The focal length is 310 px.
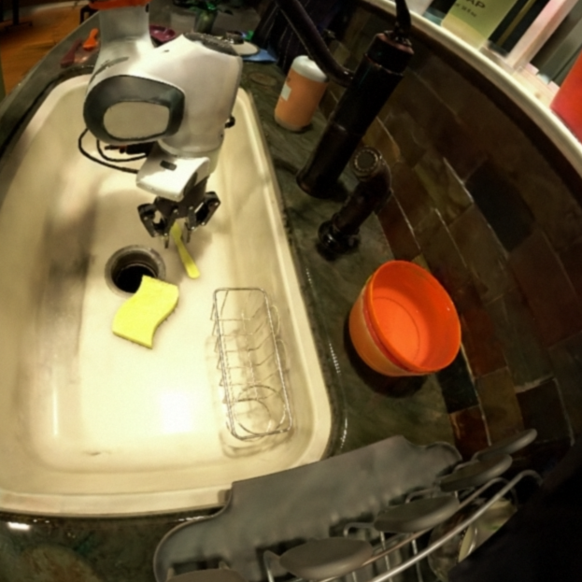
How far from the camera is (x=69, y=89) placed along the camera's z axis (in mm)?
406

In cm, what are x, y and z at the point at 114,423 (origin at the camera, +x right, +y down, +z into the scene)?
(-25.4, 19.2, 36.3)

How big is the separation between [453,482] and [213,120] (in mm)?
400

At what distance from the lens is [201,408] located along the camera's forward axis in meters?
0.423

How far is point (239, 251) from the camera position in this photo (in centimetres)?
51.2

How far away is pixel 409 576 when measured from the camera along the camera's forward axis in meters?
0.178

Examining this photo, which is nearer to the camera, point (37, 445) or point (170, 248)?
point (37, 445)

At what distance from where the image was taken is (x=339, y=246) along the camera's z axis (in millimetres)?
361

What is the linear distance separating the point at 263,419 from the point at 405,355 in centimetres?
22.7

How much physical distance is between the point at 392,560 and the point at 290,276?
0.326m

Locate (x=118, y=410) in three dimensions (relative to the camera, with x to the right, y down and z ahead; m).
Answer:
(-0.252, 0.175, 0.374)

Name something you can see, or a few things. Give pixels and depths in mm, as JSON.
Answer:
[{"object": "grey dish rack", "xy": [493, 462], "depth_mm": 146}, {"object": "yellow sponge", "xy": [144, 326], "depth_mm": 435}, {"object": "orange bowl", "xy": [417, 312], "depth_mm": 341}, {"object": "faucet spout", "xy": [310, 30], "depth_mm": 243}, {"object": "silver wire sink caddy", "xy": [278, 344], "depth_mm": 366}]

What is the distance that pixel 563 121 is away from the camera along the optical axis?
16.7 centimetres

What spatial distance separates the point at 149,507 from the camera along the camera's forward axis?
0.193 metres

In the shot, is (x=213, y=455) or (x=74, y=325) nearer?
(x=213, y=455)

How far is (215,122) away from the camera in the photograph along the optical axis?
0.305 meters

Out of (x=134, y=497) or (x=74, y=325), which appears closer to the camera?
(x=134, y=497)

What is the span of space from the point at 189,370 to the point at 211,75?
15.79 inches
